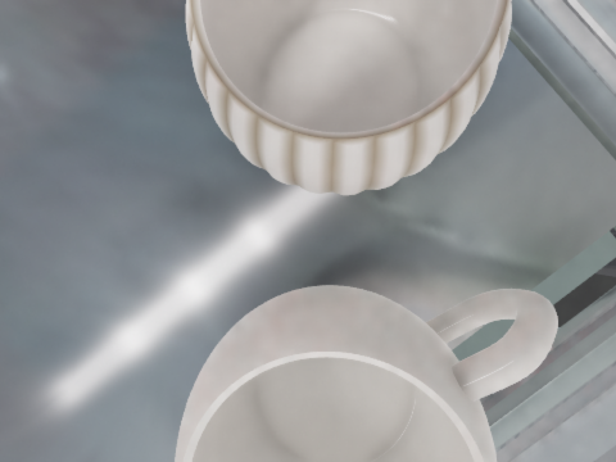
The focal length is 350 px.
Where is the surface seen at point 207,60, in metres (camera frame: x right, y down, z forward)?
(-0.027, -0.045, 0.094)

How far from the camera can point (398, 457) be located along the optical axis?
0.15 m

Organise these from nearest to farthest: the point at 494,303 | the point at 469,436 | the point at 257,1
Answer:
the point at 469,436 < the point at 494,303 < the point at 257,1

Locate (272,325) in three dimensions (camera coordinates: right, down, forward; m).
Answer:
(-0.010, 0.028, 0.104)

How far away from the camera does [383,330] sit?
0.326 ft

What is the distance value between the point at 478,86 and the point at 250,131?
6.2 cm

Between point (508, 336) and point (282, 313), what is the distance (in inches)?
2.50

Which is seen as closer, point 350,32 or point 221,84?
point 221,84

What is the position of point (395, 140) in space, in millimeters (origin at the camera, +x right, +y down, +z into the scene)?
(23, -24, 92)

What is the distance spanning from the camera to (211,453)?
134mm

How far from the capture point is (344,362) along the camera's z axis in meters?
0.16

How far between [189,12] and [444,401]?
4.78 inches

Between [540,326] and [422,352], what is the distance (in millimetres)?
32

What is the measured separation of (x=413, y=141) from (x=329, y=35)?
93mm

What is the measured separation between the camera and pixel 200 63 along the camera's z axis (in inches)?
3.86

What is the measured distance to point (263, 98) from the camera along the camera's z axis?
0.534ft

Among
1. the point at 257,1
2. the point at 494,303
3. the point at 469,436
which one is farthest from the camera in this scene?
the point at 257,1

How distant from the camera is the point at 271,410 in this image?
16.3 centimetres

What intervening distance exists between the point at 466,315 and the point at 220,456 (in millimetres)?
110

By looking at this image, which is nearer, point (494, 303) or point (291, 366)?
point (494, 303)

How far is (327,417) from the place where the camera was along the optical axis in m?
0.16

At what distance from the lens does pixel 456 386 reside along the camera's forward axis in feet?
0.31
